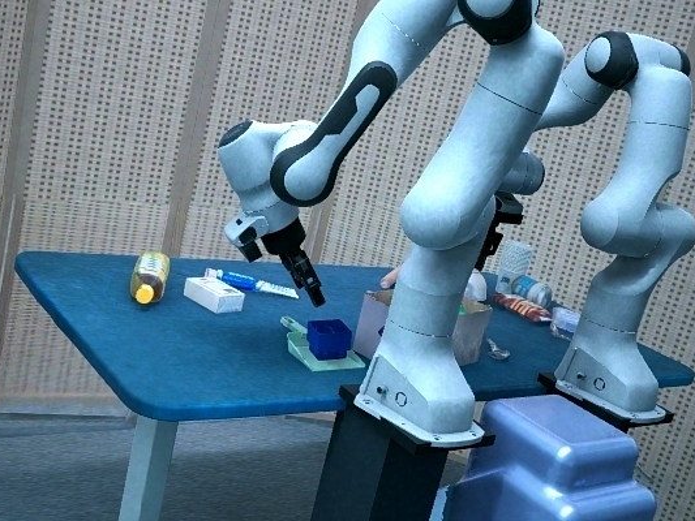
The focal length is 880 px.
The camera sees the yellow tea bottle at (153,268) at a depth of 1.68 metres.
Given the blue compartment box at (330,339) and point (30,128), the farther one from the lens is point (30,128).
Checking the light green dustpan at (297,345) against point (25,407), the farther from the camera turns out to be point (25,407).
The distance from the camera to point (468,120) comes out to 1.31 metres.
The z-distance from the camera to point (365,26) is 1.34 metres.
